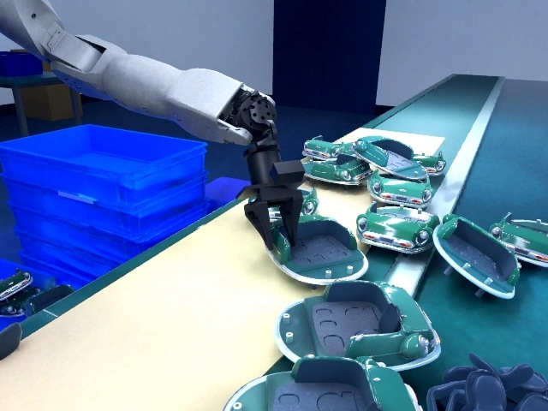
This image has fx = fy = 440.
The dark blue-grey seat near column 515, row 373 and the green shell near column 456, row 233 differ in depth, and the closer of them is the dark blue-grey seat.
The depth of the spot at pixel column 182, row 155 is 141 centimetres.
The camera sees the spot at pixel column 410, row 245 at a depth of 73 centimetres.
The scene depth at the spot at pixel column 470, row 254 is 71 centimetres.
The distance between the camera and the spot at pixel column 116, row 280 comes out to 69 centimetres.
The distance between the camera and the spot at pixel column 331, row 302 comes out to 58 centimetres.
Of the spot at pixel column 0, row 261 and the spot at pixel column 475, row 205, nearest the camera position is the spot at pixel column 475, row 205.
